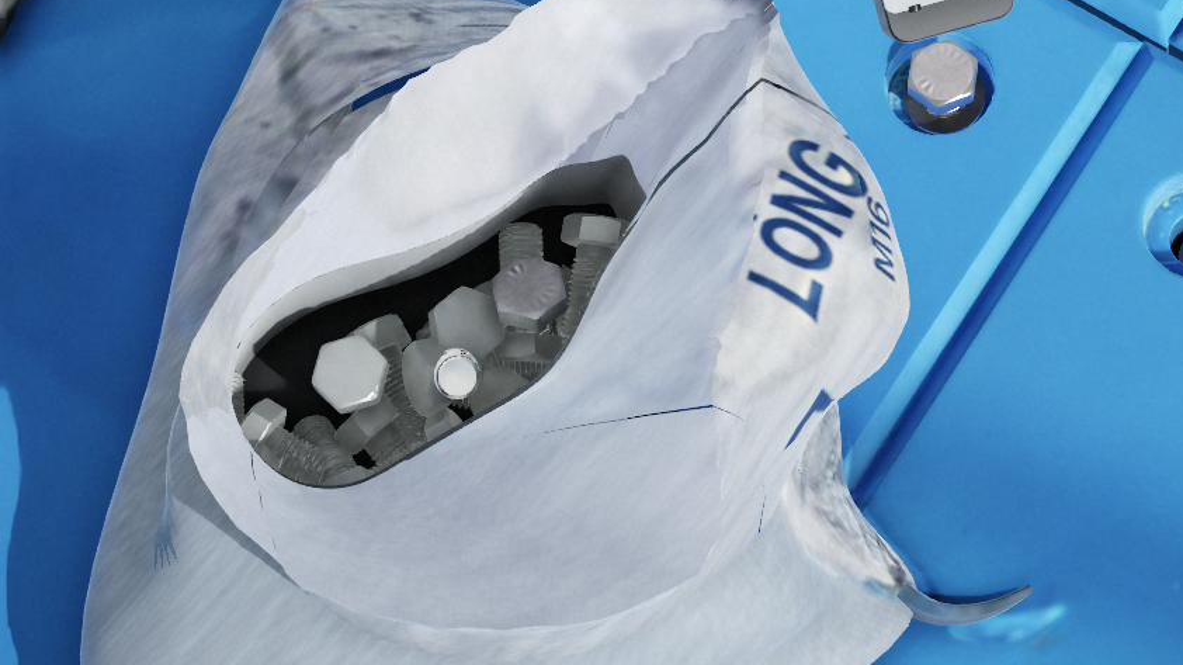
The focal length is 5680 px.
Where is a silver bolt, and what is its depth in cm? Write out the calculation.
Position in the image: (930, 75)
Edge pixels: (936, 115), (948, 39)
Size in the image = √((948 − 936)² + (115 − 39)²) = 77 px
Real size ≈ 2.8 cm
Depth = focal length × real size / size in the image = 5680 × 2.8 / 77 = 206.5 cm
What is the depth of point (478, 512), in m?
1.868
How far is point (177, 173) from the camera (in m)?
2.079
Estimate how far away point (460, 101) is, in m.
1.914
